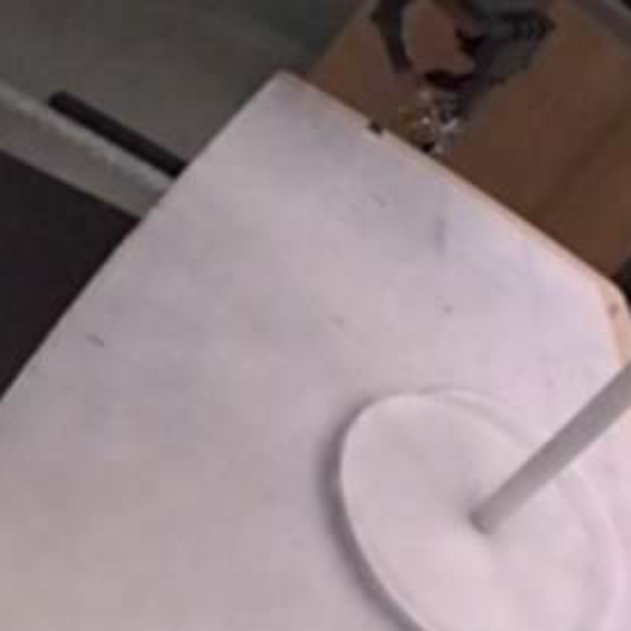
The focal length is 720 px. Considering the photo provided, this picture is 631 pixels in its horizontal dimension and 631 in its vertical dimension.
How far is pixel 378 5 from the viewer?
0.675 m

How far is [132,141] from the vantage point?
1747 millimetres

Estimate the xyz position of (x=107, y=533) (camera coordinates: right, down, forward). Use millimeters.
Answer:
(-97, 97, 309)

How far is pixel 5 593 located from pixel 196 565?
0.094m

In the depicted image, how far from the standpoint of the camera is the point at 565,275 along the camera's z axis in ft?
2.825

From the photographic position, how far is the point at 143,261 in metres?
0.465

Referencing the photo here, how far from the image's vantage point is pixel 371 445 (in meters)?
0.429

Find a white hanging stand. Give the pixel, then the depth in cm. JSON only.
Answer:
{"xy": [413, 535], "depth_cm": 39.0}

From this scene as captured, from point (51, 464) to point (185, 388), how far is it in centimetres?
10.0

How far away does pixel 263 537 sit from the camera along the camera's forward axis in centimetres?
35.2

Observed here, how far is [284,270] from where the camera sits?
540 mm

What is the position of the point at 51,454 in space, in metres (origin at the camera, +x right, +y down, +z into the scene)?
(-0.128, 0.064, 0.325)

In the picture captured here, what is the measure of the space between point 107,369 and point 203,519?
101mm

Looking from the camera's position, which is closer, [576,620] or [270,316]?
[576,620]

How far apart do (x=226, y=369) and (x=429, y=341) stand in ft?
0.668

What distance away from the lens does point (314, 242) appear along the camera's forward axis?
1.944ft
